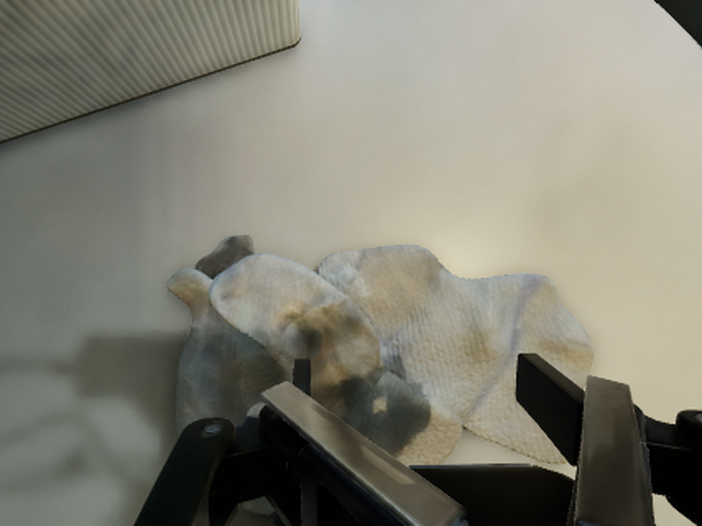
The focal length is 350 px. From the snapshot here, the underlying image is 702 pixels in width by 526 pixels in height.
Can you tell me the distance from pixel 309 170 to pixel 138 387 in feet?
0.72

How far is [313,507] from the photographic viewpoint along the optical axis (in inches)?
3.17

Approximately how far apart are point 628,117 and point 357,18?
253 millimetres

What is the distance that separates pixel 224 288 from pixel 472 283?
0.607 ft

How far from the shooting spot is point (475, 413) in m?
0.26

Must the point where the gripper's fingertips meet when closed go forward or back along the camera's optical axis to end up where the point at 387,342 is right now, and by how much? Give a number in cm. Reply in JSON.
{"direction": "forward", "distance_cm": 9.9}

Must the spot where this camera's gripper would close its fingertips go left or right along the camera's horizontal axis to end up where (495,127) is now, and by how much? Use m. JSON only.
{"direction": "right", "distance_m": 0.098}

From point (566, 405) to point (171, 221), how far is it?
28.7 cm

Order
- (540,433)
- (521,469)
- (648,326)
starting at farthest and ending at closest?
(648,326) > (540,433) > (521,469)

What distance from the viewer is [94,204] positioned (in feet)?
0.94

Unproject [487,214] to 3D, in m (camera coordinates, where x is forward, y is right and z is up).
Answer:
(0.297, 0.112, 0.040)

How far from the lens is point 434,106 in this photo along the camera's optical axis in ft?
1.02

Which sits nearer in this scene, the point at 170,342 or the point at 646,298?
the point at 170,342

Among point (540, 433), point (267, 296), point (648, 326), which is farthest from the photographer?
point (648, 326)

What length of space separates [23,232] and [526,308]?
40.8 cm

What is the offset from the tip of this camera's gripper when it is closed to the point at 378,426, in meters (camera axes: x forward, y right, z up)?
(0.079, -0.008, -0.066)

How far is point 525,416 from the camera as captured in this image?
0.27m

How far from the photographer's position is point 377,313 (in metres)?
0.27

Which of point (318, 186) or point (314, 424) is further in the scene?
point (318, 186)

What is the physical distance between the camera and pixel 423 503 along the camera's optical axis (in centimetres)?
6.2

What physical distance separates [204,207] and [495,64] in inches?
11.15

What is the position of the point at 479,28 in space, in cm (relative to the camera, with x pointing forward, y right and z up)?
(32.4, 11.5, 21.2)

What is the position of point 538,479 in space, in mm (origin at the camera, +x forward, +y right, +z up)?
(80, 42, -48)

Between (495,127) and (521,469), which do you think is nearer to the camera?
(521,469)

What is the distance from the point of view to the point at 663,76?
0.32 meters

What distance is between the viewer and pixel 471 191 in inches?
11.80

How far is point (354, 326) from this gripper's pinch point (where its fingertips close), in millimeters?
83
